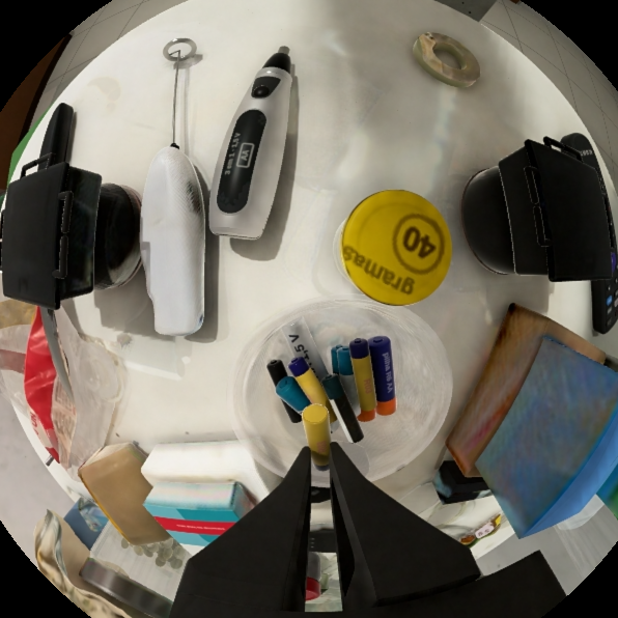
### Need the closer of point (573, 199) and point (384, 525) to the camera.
point (384, 525)

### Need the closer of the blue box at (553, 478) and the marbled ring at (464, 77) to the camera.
the blue box

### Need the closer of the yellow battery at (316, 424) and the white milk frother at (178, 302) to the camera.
the yellow battery

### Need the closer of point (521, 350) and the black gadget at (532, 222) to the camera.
the black gadget at (532, 222)

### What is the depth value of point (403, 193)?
3.2 in

